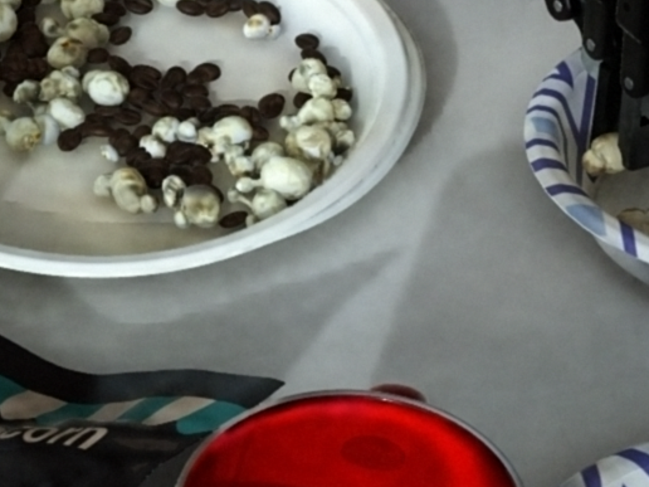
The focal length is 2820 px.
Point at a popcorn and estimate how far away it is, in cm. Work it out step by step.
Pixel: (608, 161)
Endpoints: (582, 158), (619, 151)
Apparent size = sqrt((619 - 582)^2 + (158 - 151)^2) = 38 px
Actual size ≈ 1.3 cm
Distance from the camera = focal length * actual size / apparent size = 2820 * 1.3 / 38 = 96.5 cm
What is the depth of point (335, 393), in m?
0.737
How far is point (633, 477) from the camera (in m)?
0.818
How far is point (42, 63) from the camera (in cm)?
104.3
